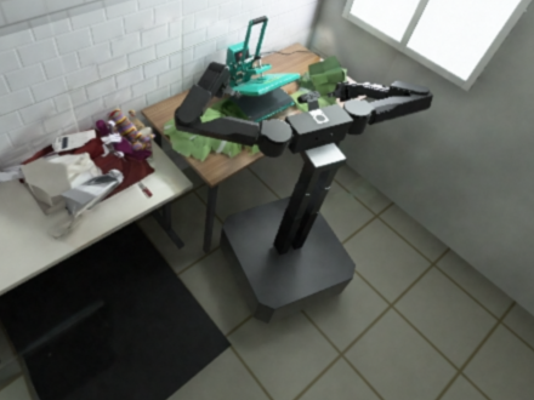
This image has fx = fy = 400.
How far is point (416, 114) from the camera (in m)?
2.384
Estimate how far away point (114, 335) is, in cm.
212.1
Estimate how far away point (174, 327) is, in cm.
216.8
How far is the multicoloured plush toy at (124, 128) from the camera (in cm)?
203.1
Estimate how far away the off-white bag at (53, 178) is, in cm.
194.3
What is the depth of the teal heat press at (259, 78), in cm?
213.0
